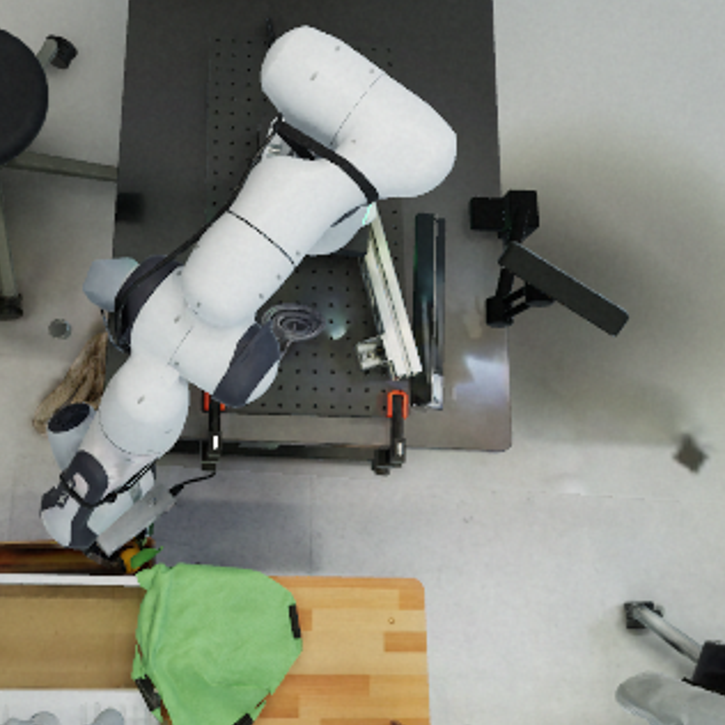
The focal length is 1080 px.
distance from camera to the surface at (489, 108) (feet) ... 5.8
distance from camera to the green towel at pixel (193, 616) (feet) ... 5.3
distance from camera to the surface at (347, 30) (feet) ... 5.7
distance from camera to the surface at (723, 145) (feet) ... 8.8
